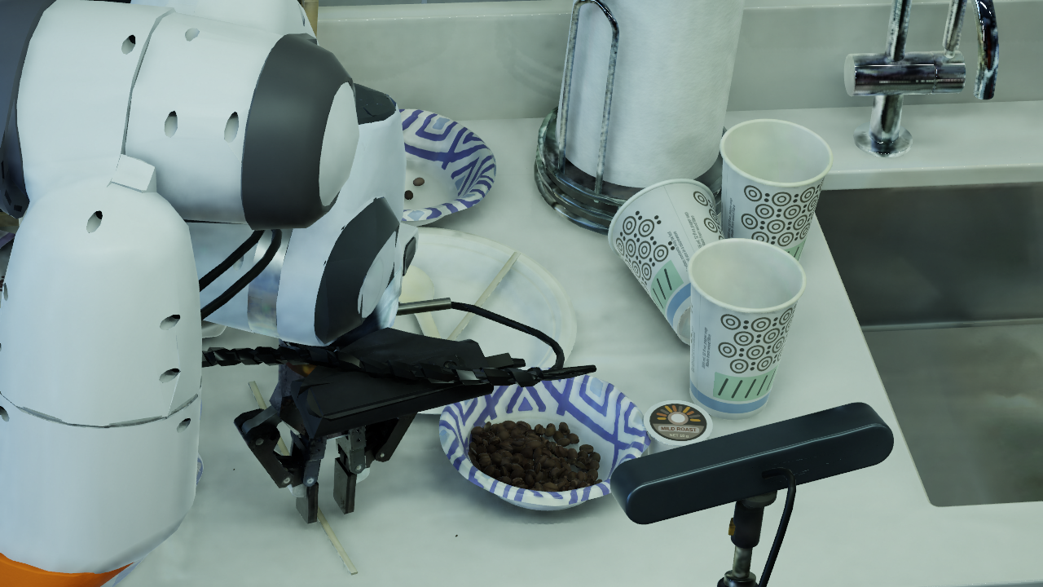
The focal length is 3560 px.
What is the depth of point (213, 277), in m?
2.06
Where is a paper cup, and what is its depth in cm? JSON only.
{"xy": [759, 285], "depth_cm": 268.0}
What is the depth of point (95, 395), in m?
1.85
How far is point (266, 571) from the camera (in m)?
2.50
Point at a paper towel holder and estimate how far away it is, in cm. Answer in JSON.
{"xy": [547, 150], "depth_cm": 288.0}
